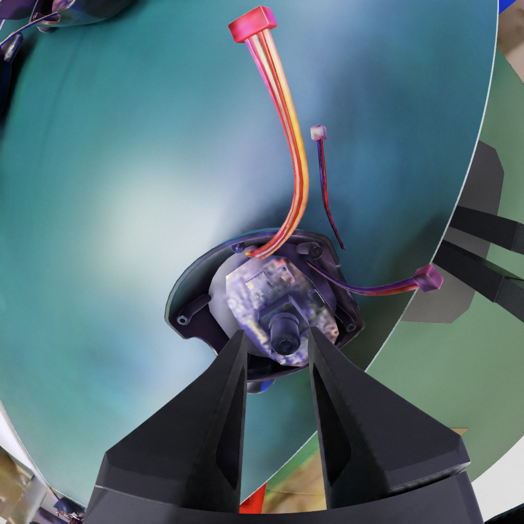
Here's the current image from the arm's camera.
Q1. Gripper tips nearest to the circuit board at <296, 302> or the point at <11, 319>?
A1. My pick is the circuit board at <296, 302>.

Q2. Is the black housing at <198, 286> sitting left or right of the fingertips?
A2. That's left.

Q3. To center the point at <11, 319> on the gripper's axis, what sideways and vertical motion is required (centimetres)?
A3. The sideways and vertical offset from the gripper's axis to the point at <11, 319> is 25.1 centimetres left and 5.1 centimetres down.

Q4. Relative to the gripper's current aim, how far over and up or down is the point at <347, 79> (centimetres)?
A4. I'd say 3.9 centimetres right and 11.2 centimetres up.

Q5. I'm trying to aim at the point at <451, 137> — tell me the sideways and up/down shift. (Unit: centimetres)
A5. The offset is 10.8 centimetres right and 8.9 centimetres up.

